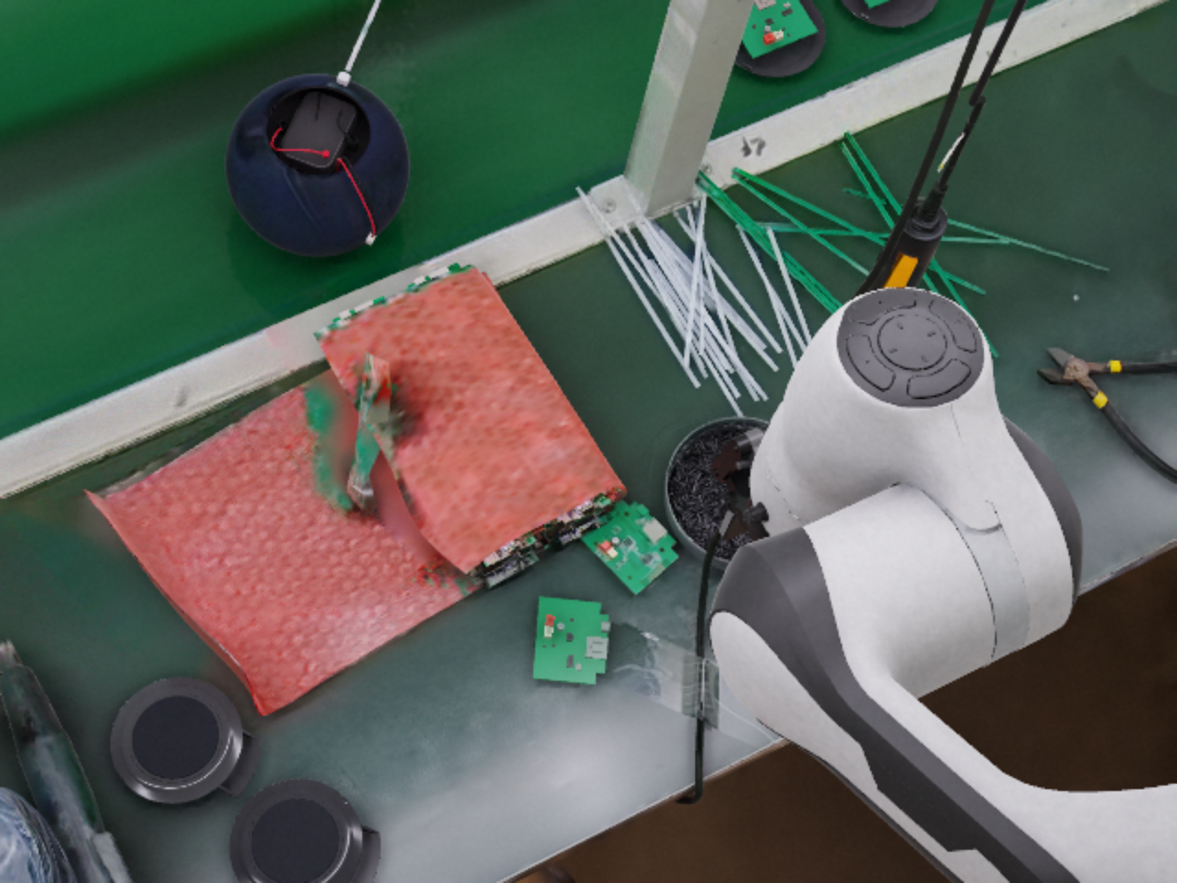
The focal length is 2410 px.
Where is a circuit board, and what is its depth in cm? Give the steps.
Position in the image: (646, 541)
Opposite edges: (610, 520), (659, 573)
Size in the image = √((659 - 610)² + (573 - 520)²) = 72 px
Physical size ≈ 5.2 cm
Distance from the camera = focal length · physical size / size in the image = 2410 · 5.2 / 72 = 174.1 cm
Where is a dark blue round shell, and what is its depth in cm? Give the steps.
Position in the image: (284, 175)
Opposite edges: (249, 103), (386, 227)
Size in the image = √((386 - 249)² + (227 - 103)²) = 185 px
Physical size ≈ 13.2 cm
Distance from the camera = focal length · physical size / size in the image = 2410 · 13.2 / 185 = 172.0 cm
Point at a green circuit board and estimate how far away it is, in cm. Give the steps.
Position in the image: (565, 633)
Opposite edges: (567, 682), (575, 599)
Size in the image = √((575 - 567)² + (682 - 599)²) = 83 px
Physical size ≈ 6.0 cm
Distance from the camera = focal length · physical size / size in the image = 2410 · 6.0 / 83 = 174.2 cm
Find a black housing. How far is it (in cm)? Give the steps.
Position in the image: (210, 747)
Opposite edges: (110, 740), (260, 740)
Size in the image = 260 - 110 = 150 px
Physical size ≈ 10.1 cm
Distance from the camera = focal length · physical size / size in the image = 2410 · 10.1 / 150 = 162.3 cm
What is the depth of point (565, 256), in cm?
181.6
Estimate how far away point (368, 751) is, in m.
1.652
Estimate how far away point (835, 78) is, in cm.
191.3
